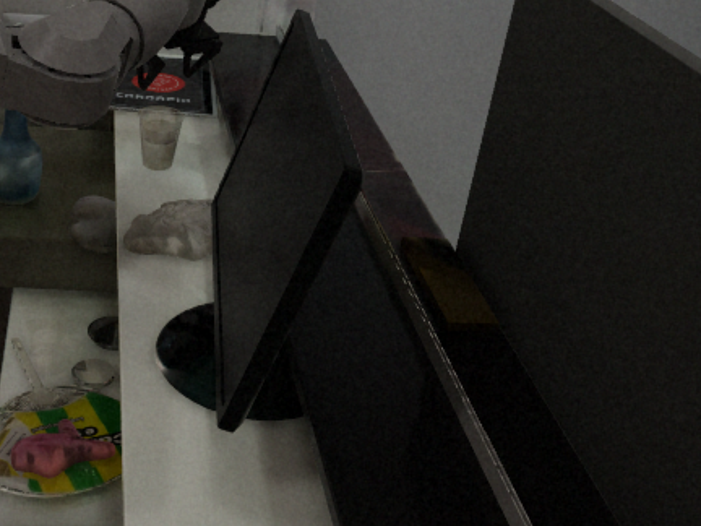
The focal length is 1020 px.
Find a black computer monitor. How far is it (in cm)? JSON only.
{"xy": [229, 361], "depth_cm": 99.7}
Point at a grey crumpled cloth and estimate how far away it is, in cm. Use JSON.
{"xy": [193, 244], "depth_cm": 137.1}
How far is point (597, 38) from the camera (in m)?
1.010
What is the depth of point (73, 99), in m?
1.053
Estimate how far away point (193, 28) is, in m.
1.496
